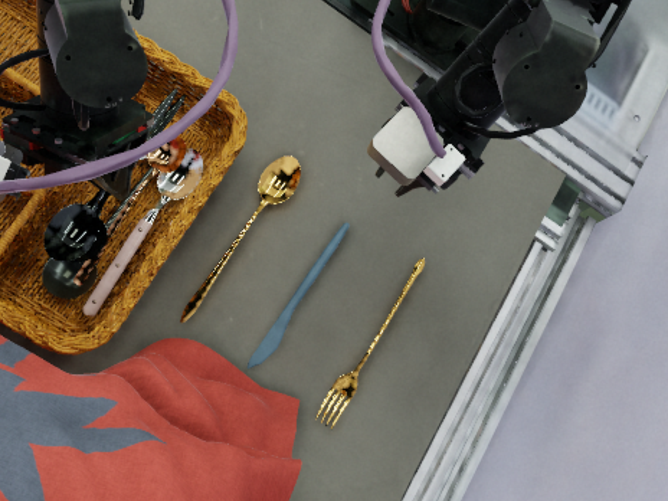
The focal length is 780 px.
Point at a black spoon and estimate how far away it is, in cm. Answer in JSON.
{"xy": [81, 232], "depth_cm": 67.7}
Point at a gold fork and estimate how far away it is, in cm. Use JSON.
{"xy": [349, 383], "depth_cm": 80.1}
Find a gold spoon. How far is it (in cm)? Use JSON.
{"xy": [287, 169], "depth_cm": 83.6}
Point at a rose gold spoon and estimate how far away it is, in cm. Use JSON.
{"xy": [163, 154], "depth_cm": 79.0}
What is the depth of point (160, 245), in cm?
72.3
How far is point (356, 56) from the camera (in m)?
0.904
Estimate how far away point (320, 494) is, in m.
0.770
